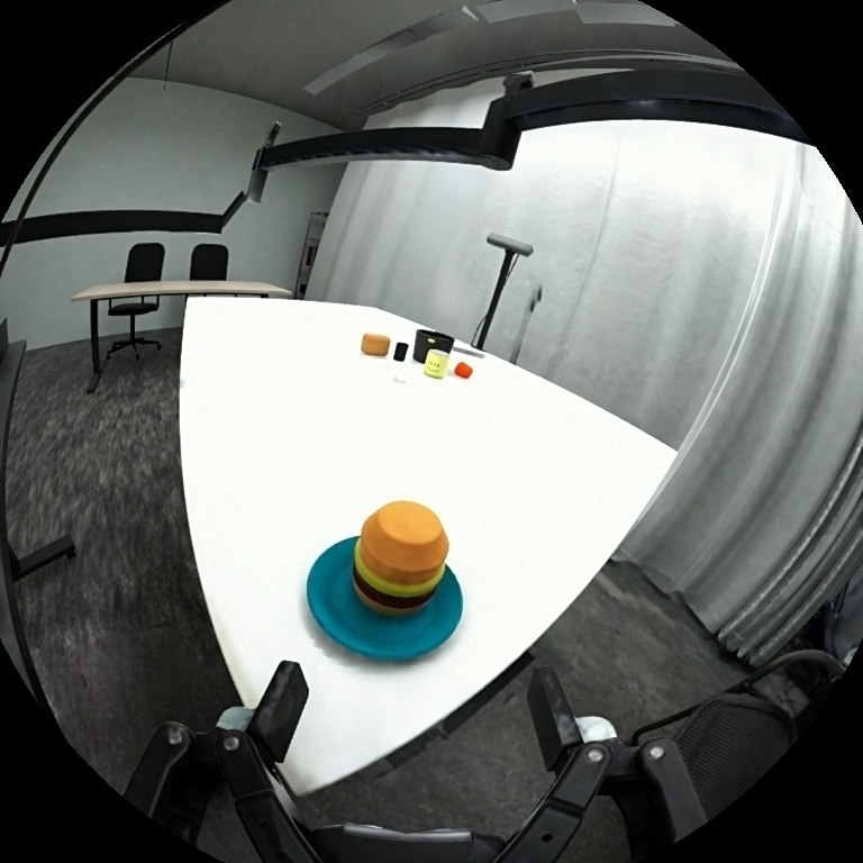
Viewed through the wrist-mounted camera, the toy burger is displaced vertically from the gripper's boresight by 0.01 meters up.
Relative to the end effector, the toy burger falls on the left.
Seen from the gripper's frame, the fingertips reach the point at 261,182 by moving 0.16 meters to the left, 0.31 meters up and 0.16 meters forward.
